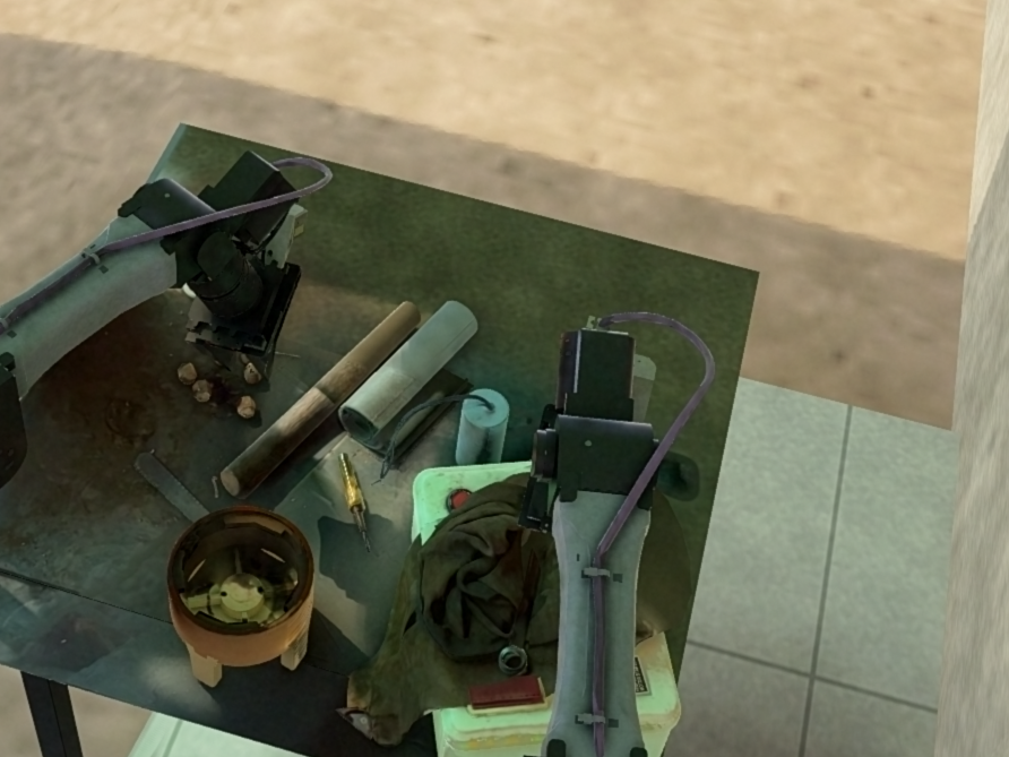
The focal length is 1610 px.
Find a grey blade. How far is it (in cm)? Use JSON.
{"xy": [166, 484], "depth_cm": 167.5}
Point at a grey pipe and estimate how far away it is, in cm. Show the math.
Position in the image: (422, 362)
Opposite edges: (348, 431), (469, 310)
Span in the image = √((469 - 348)² + (431 - 310)²) = 171 px
Real span ≈ 19.3 cm
Distance = focal length · real span / span in the image = 1610 · 19.3 / 171 = 181.7 cm
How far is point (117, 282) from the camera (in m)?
1.325
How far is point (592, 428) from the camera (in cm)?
112.3
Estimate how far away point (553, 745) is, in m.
1.010
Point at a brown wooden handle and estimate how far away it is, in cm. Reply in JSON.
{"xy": [365, 357], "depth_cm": 176.4}
